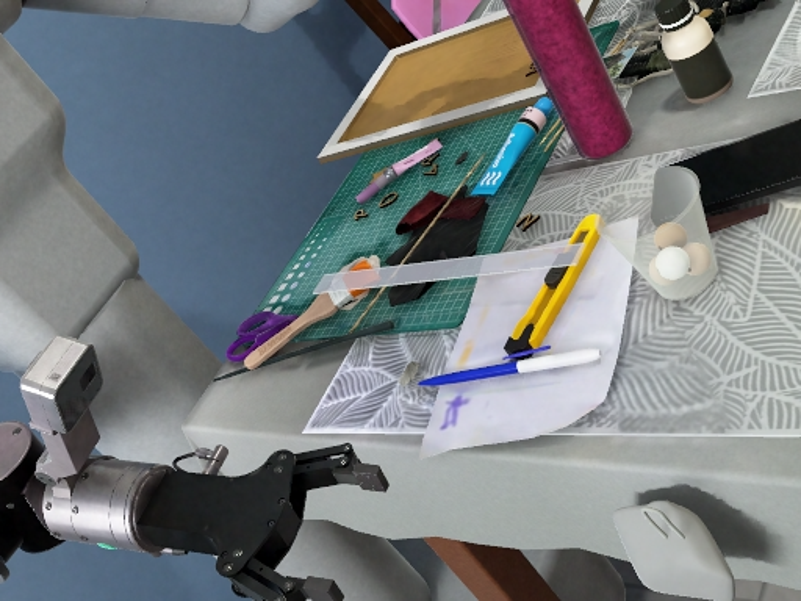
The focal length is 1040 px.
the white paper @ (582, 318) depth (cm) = 79.7
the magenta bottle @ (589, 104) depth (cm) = 91.3
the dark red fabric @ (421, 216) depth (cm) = 102.4
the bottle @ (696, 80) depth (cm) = 91.3
